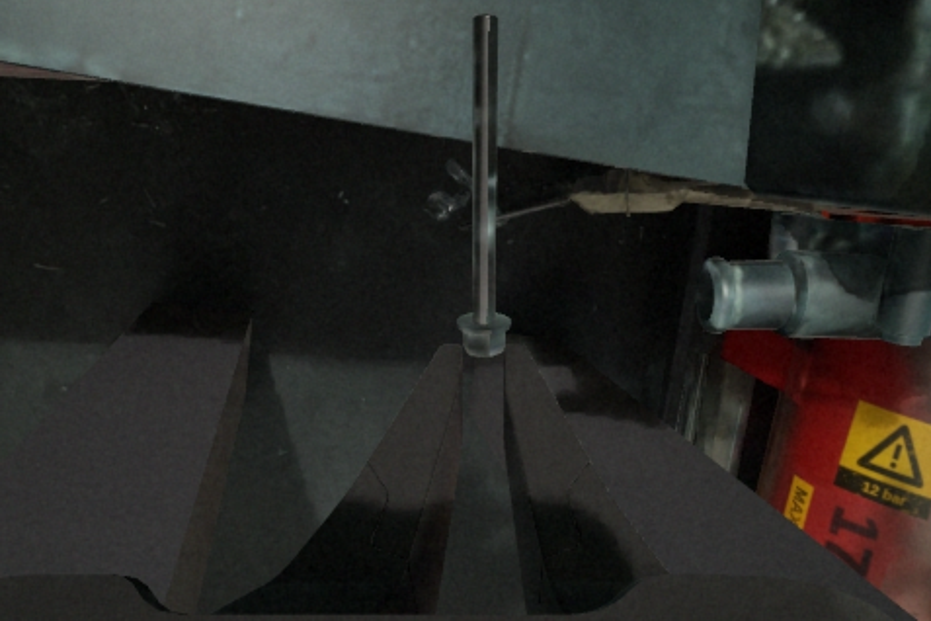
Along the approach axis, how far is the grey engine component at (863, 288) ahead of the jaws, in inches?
Approx. 3 in.
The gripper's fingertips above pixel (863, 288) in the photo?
No.
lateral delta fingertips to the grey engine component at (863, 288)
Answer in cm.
My estimate is 12 cm right.
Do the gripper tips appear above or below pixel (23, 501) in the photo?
In the photo, the gripper tips are above pixel (23, 501).
